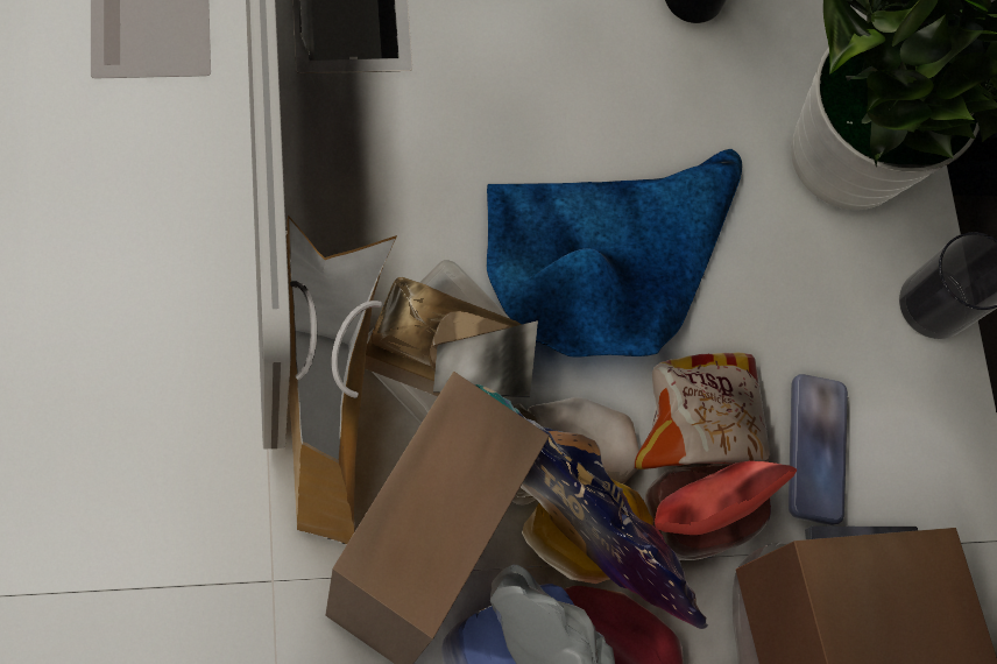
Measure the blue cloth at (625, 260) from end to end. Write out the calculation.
Physical span ~ 22.5 cm
Edges: (490, 281), (713, 248)
Span in the image = sqrt((713 - 490)**2 + (281 - 248)**2) = 225 px
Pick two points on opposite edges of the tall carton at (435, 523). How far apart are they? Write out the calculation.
Physical span ~ 8.8 cm
Edges: (380, 490), (481, 552)
Span in the image = sqrt((481 - 380)**2 + (552 - 490)**2) = 119 px
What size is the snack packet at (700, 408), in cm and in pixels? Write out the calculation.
Physical span ~ 9.9 cm
Edges: (653, 412), (762, 405)
Span in the image = sqrt((762 - 653)**2 + (412 - 405)**2) = 109 px
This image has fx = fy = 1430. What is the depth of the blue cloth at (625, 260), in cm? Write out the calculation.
Depth = focal length * physical span / span in the image = 1430 * 22.5 / 225 = 143.0 cm
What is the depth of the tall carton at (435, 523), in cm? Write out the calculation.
Depth = focal length * physical span / span in the image = 1430 * 8.8 / 119 = 105.7 cm
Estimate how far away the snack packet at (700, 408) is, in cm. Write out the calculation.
Depth = focal length * physical span / span in the image = 1430 * 9.9 / 109 = 129.9 cm
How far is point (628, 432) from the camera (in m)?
1.323
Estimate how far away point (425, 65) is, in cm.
145.8
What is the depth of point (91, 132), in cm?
140.6
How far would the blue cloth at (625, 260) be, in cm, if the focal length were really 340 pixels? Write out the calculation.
Depth = focal length * physical span / span in the image = 340 * 22.5 / 225 = 34.0 cm
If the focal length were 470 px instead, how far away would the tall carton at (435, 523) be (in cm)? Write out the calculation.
Depth = focal length * physical span / span in the image = 470 * 8.8 / 119 = 34.8 cm
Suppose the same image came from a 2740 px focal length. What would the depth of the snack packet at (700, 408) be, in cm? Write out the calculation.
Depth = focal length * physical span / span in the image = 2740 * 9.9 / 109 = 248.9 cm
